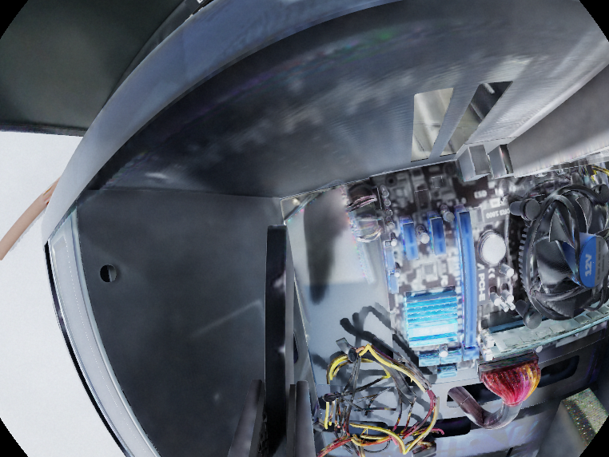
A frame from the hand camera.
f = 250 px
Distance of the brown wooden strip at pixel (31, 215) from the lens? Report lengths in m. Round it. 0.23 m
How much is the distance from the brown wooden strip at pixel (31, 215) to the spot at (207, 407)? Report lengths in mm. 452 mm
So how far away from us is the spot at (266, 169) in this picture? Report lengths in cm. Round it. 11 cm
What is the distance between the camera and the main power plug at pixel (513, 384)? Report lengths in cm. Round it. 10 cm
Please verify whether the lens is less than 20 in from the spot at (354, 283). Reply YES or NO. YES
